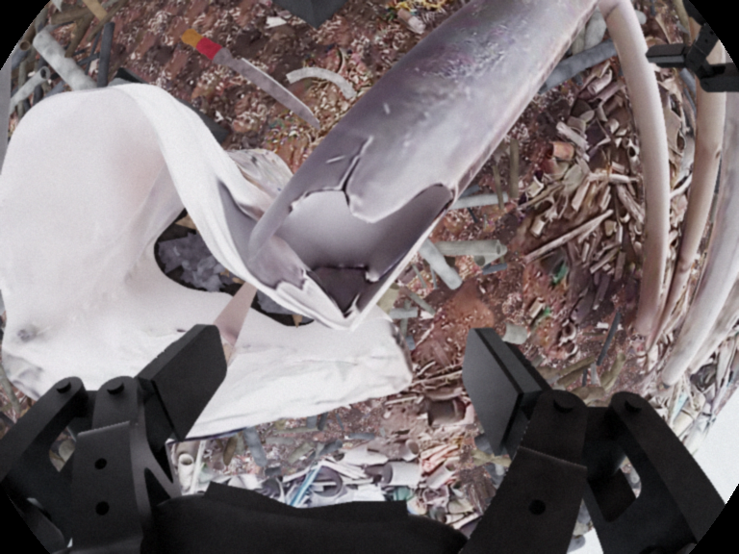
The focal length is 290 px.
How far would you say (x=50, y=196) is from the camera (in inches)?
3.34

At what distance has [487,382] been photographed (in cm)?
7.3

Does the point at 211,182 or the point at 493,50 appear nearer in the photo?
the point at 211,182

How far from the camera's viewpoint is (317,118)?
1.696 ft

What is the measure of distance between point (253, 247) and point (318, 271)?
0.347ft

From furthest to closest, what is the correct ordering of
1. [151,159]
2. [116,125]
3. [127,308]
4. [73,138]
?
[127,308] > [151,159] > [116,125] > [73,138]

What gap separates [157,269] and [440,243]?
0.575 metres

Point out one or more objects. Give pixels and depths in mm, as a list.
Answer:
- long beige pipe [653, 236]: 470 mm
- knife [270, 85]: 468 mm
- grey broken pipe [400, 180]: 173 mm
- white curved pipe bend [344, 83]: 476 mm

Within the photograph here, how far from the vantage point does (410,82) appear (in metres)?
0.169

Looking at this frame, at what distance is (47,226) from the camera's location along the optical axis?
0.091 meters

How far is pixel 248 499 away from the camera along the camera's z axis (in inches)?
1.26

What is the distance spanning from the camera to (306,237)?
0.906 feet

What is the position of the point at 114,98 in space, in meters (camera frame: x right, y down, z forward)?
(-0.122, -0.085, 0.082)

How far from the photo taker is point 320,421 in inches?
33.67

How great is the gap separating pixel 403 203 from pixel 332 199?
11.3 cm

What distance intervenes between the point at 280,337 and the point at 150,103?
1.257 ft

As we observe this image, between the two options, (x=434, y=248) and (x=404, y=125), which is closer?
(x=404, y=125)

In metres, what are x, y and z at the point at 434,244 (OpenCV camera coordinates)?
(0.151, -0.075, 0.662)
